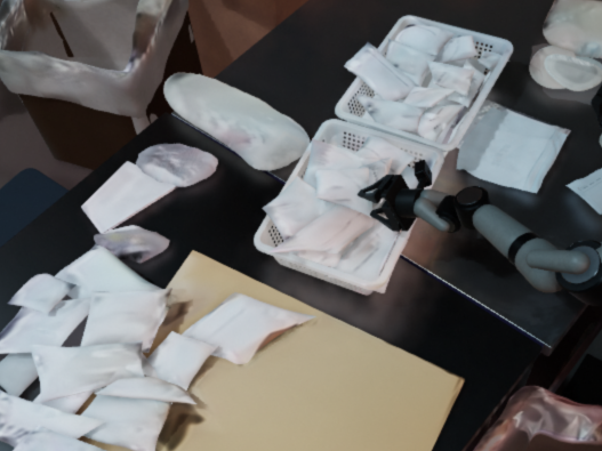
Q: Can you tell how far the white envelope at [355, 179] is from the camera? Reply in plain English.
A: Relative to the camera, the white envelope at [355, 179] sits at a depth of 1.7 m.
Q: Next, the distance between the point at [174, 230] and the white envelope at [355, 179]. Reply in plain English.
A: The Euclidean distance from the point at [174, 230] to the white envelope at [355, 179] measures 0.5 m.
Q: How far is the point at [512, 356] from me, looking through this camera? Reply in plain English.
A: The distance from the camera to the point at [512, 356] comes out to 1.5 m.
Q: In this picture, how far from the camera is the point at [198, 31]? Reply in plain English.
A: From the look of it, the point at [198, 31] is 3.0 m from the camera.
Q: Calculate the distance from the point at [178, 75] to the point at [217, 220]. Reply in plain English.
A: The point at [178, 75] and the point at [217, 220] are 0.5 m apart.
